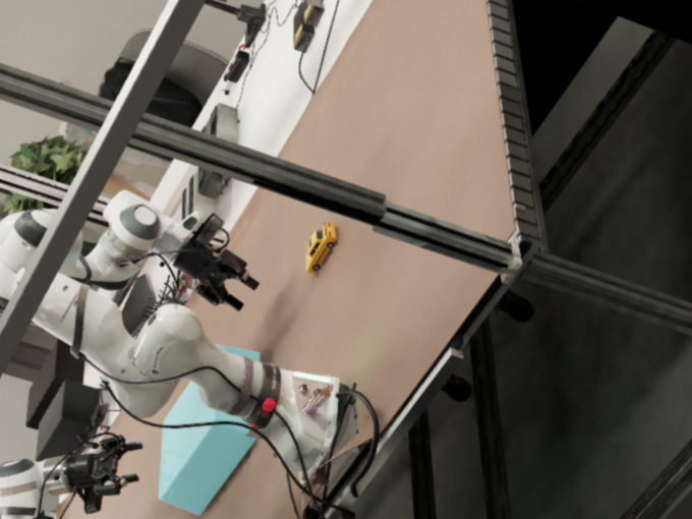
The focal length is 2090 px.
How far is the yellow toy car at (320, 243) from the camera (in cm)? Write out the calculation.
True span ≈ 11.1 cm
Endpoints: (306, 267), (333, 224)
Span in the image = √((333 - 306)² + (267 - 224)²) = 51 px
Depth = focal length · true span / span in the image = 2090 · 11.1 / 51 = 454.9 cm
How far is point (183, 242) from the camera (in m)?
4.390
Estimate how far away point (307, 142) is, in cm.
472.8
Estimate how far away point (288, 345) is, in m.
4.412
